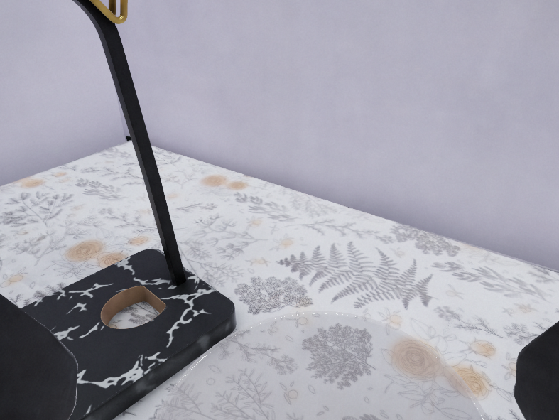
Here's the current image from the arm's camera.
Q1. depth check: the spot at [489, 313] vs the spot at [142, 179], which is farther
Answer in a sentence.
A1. The spot at [142, 179] is deeper.

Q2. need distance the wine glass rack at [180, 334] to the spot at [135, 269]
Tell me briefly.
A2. Around 10.4 centimeters.

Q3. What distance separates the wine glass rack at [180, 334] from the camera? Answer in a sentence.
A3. I'd say 34.9 centimeters.

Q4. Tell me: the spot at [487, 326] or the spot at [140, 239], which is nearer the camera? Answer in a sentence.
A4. The closer one is the spot at [487, 326].

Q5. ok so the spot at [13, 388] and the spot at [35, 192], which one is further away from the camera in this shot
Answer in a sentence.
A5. The spot at [35, 192] is deeper.

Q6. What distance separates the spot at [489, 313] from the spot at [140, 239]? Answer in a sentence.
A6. I get 37.3 centimeters.

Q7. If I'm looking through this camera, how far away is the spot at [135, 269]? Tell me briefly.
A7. Approximately 42.4 centimeters.

